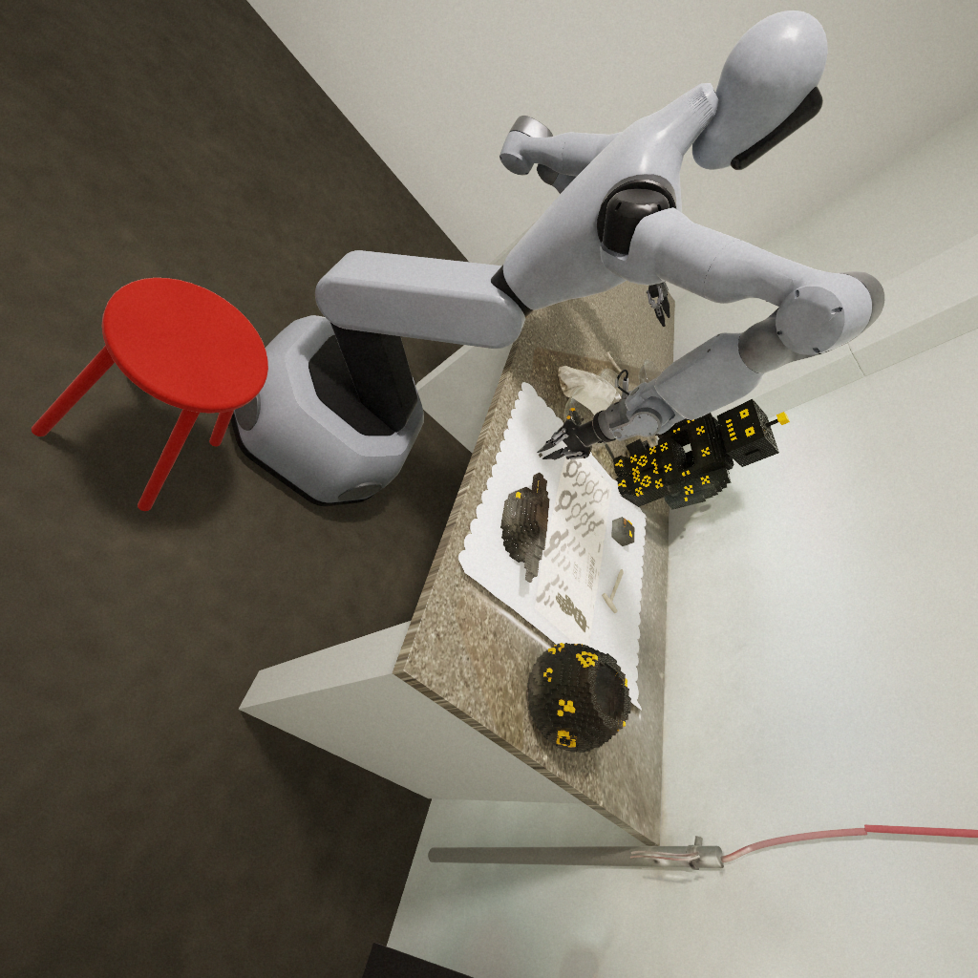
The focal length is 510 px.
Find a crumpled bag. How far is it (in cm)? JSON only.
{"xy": [593, 384], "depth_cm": 140.4}
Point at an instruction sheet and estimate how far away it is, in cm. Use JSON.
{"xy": [568, 579], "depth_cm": 110.6}
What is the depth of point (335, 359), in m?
1.487
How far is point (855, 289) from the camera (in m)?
0.619
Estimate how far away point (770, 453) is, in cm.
125.5
